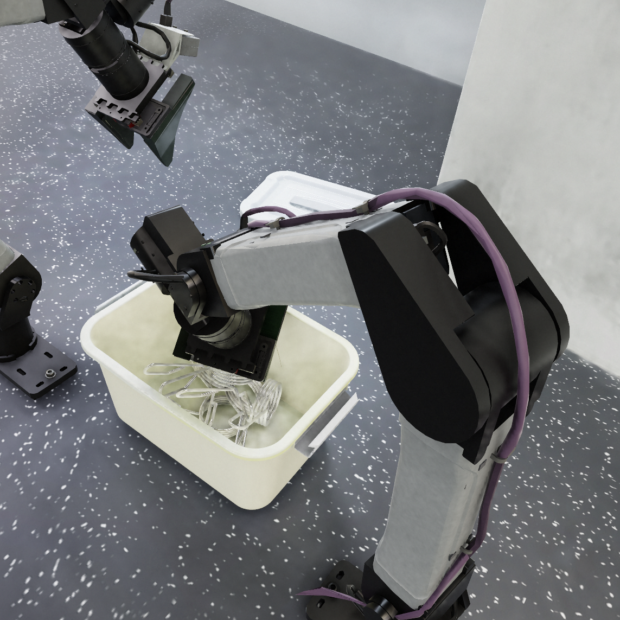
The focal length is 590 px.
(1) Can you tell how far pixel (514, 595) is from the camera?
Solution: It's 619 mm away.
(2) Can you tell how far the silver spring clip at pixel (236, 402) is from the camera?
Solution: It's 732 mm away.
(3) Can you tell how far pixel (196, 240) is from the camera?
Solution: It's 552 mm away.
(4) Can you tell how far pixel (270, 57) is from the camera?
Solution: It's 1763 mm away.
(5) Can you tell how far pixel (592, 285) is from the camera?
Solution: It's 846 mm away.
